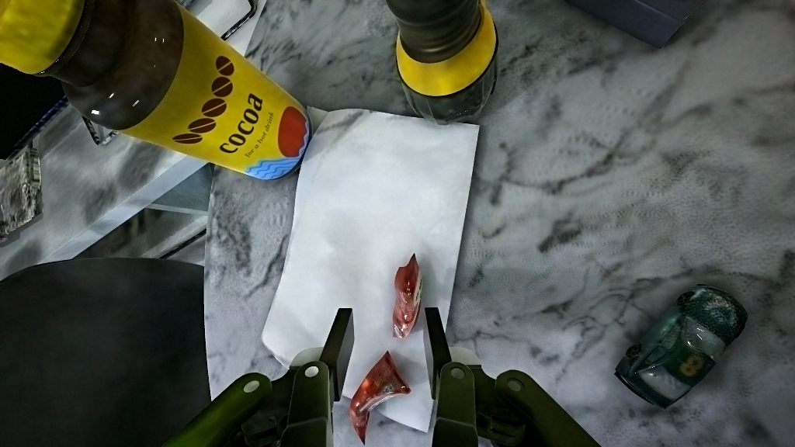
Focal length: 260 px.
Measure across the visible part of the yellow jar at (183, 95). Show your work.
Real span ~ 7.6 cm
Edge pixels: (149, 142), (224, 40)
Span in the image = sqrt((224 - 149)**2 + (142 - 40)**2) = 127 px
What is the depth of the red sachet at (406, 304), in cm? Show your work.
Real span ~ 5.0 cm
Edge pixels: (405, 336), (409, 260)
Span in the image = sqrt((409 - 405)**2 + (336 - 260)**2) = 76 px
Depth = focal length * real span / span in the image = 260 * 5.0 / 76 = 17.1 cm
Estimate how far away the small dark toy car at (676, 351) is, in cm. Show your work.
Real span ~ 7.2 cm
Edge pixels: (635, 394), (732, 295)
Span in the image = sqrt((732 - 635)**2 + (394 - 295)**2) = 139 px
Depth = focal length * real span / span in the image = 260 * 7.2 / 139 = 13.5 cm
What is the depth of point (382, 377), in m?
0.18
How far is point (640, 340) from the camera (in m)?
0.15
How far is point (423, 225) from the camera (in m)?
0.20
